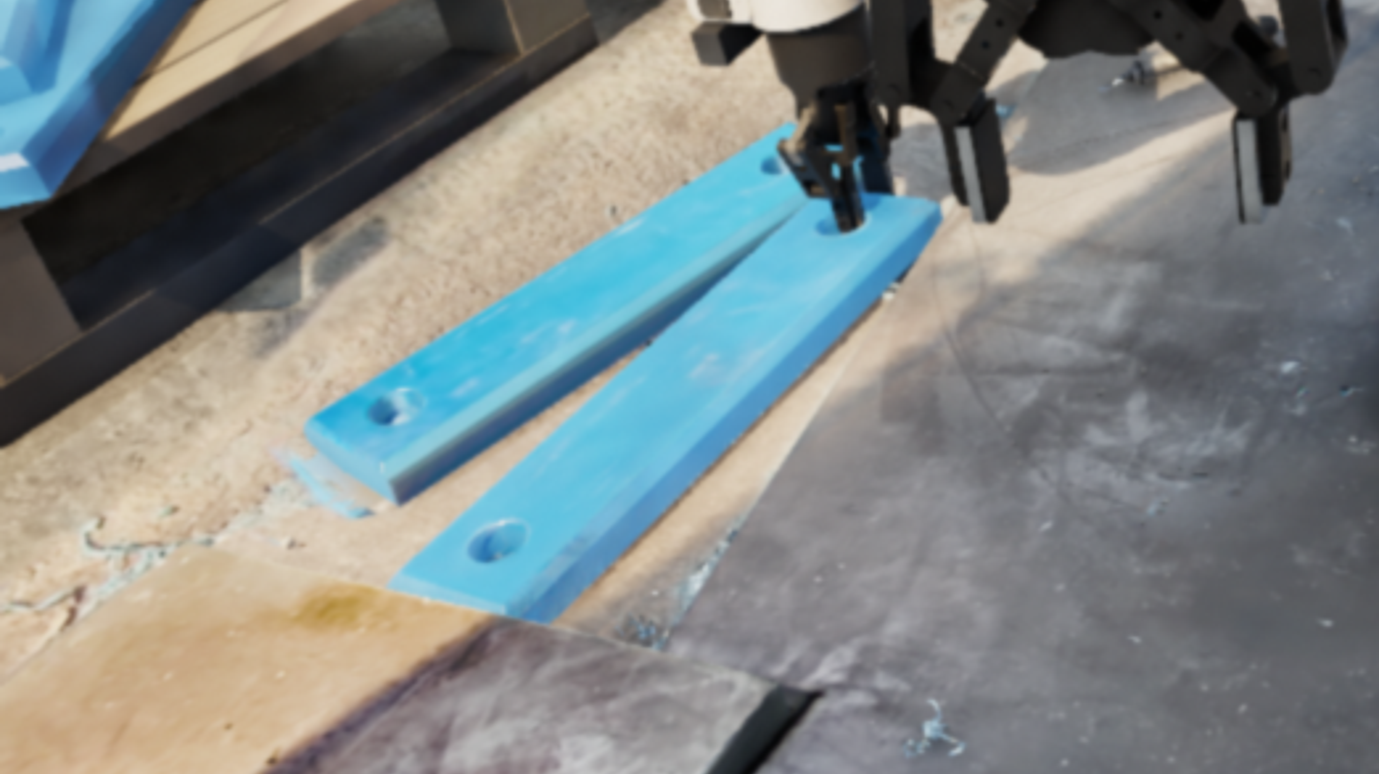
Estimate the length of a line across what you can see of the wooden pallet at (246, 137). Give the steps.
Actual span: about 19.6 cm
Endpoints: (174, 31), (314, 237)
Span in pixels = sqrt((314 - 174)^2 + (237 - 31)^2) = 249 px
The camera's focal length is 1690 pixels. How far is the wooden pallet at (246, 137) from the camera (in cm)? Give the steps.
Distance = focal length * actual span / span in pixels = 1690 * 19.6 / 249 = 133.0 cm
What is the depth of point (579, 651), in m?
0.915
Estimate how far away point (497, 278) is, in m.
1.343
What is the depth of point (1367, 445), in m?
0.937
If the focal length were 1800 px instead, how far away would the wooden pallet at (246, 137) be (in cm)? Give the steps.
Distance = focal length * actual span / span in pixels = 1800 * 19.6 / 249 = 141.7 cm
